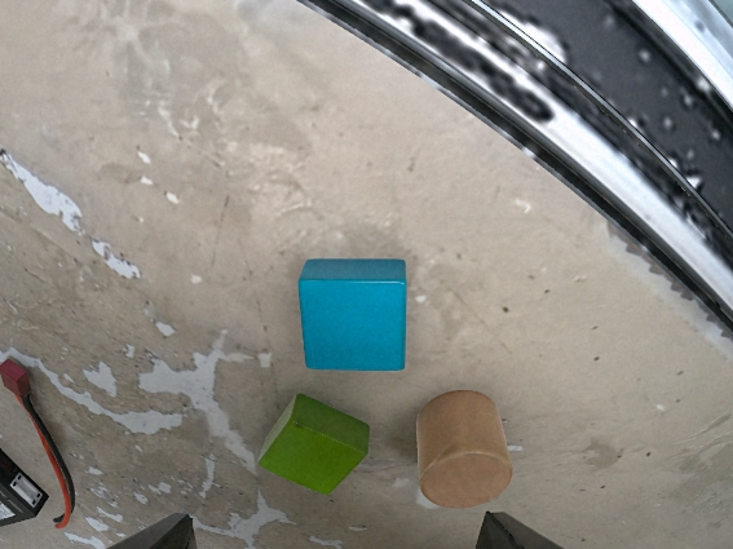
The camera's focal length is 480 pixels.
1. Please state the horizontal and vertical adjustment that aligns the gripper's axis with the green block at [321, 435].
left by 0.7 cm, down by 2.0 cm
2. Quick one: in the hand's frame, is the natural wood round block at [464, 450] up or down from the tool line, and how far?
down by 1.4 cm
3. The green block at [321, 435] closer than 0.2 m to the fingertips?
yep
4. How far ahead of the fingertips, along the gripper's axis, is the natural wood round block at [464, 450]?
5.3 cm
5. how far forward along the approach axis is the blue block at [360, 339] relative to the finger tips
6.2 cm
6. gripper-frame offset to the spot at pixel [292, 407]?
left by 1.7 cm, down by 1.2 cm, forward by 7.8 cm
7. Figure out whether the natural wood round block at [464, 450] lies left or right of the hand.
right
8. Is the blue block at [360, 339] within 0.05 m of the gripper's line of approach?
yep
